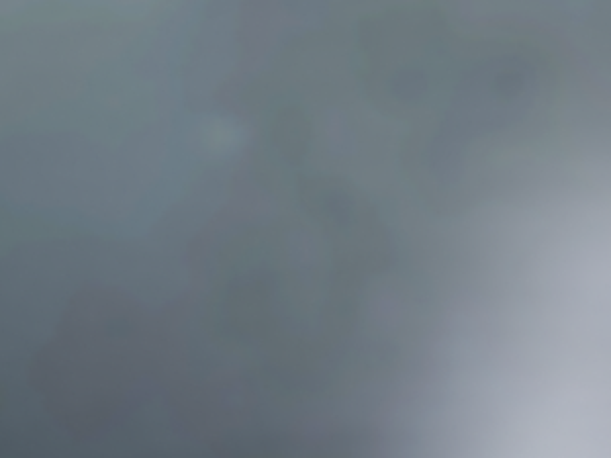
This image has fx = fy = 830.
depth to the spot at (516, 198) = 0.088 m
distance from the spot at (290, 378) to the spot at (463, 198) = 0.027 m
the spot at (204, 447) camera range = 0.084 m
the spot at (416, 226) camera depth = 0.088 m
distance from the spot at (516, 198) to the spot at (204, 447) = 0.042 m
